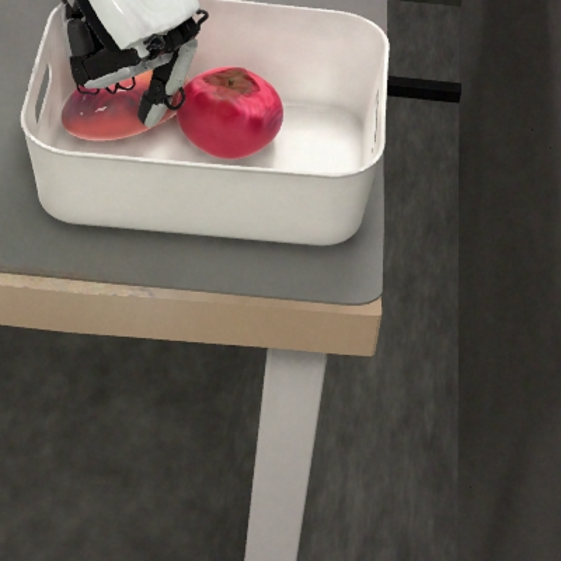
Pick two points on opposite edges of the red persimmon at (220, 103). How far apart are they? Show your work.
Actual size: about 8.2 cm
Opposite edges: (194, 77), (264, 147)
Apparent size = sqrt((264 - 194)^2 + (147 - 77)^2) = 99 px
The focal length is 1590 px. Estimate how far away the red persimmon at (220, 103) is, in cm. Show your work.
Distance from the camera = focal length * actual size / apparent size = 1590 * 8.2 / 99 = 131.7 cm
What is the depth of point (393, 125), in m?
2.599
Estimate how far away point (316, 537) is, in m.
2.025
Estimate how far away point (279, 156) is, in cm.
134.5
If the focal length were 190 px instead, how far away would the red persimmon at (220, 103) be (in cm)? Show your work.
Distance from the camera = focal length * actual size / apparent size = 190 * 8.2 / 99 = 15.7 cm
